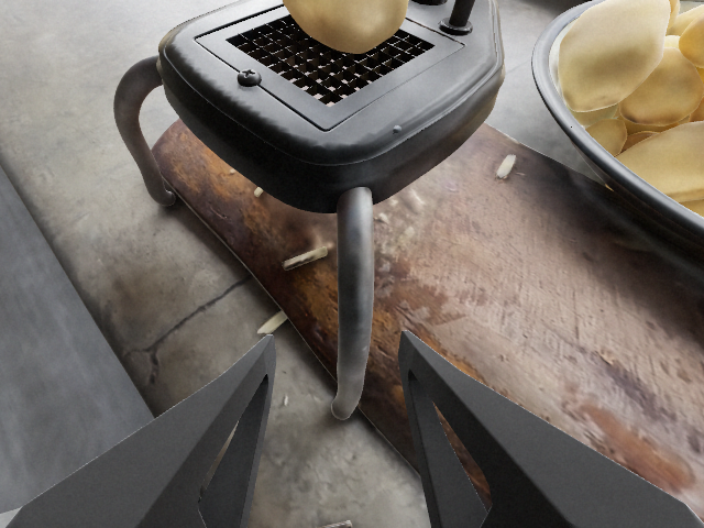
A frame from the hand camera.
farthest of the black fry cutter seen at (284, 162) and the peeled potato seen at (629, 35): The peeled potato.
farther from lens, the bowl seen at (543, 46) or the spot at pixel (507, 328): The bowl seen at (543, 46).
the spot at pixel (538, 166) z distance from camera: 31 centimeters.
the spot at pixel (298, 187) vs the spot at pixel (686, 160) nearer camera: The spot at pixel (298, 187).
